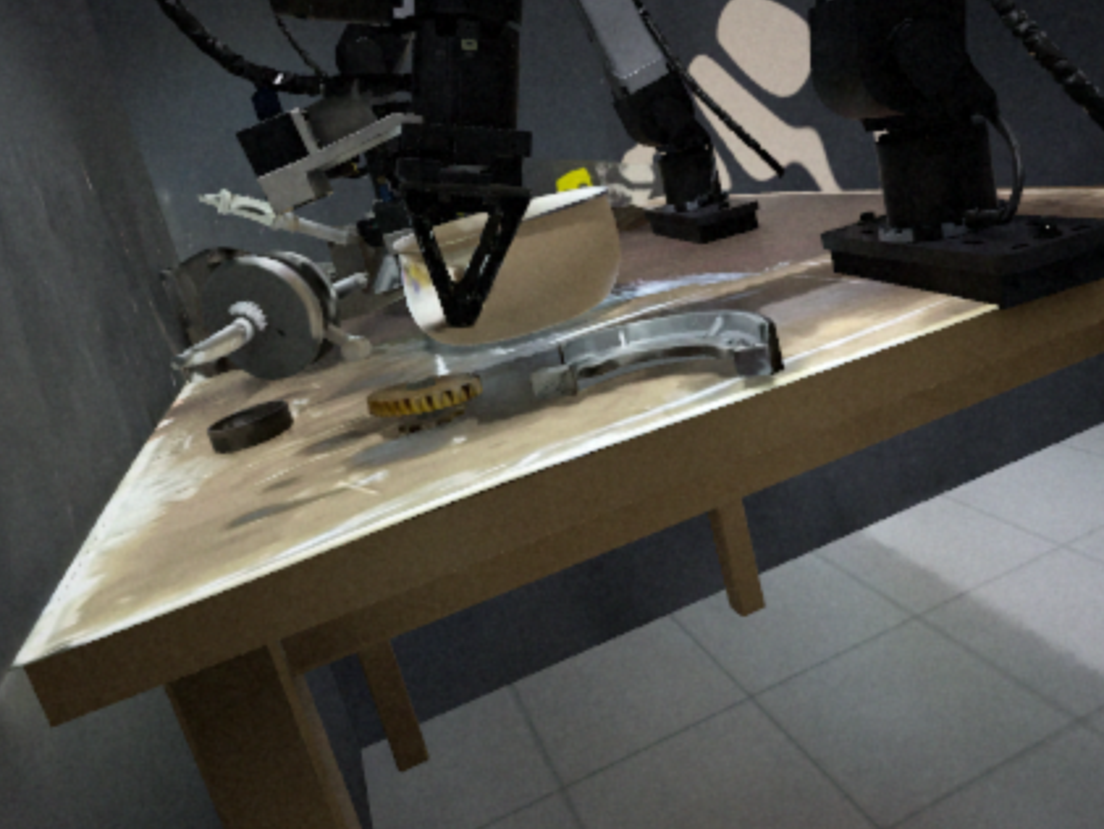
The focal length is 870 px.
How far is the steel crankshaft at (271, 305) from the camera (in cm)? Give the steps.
Actual size ≈ 11.0 cm
Edges: (271, 251), (271, 380)
Apparent size = 380 - 251 = 129 px
Depth = focal length * actual size / apparent size = 870 * 11.0 / 129 = 74.2 cm
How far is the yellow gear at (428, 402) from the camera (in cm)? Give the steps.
Actual size ≈ 6.0 cm
Edges: (375, 416), (482, 389)
Apparent size = sqrt((482 - 375)^2 + (416 - 389)^2) = 110 px
Depth = focal length * actual size / apparent size = 870 * 6.0 / 110 = 47.5 cm
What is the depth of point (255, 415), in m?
0.587
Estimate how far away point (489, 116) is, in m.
0.450
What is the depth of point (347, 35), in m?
0.838
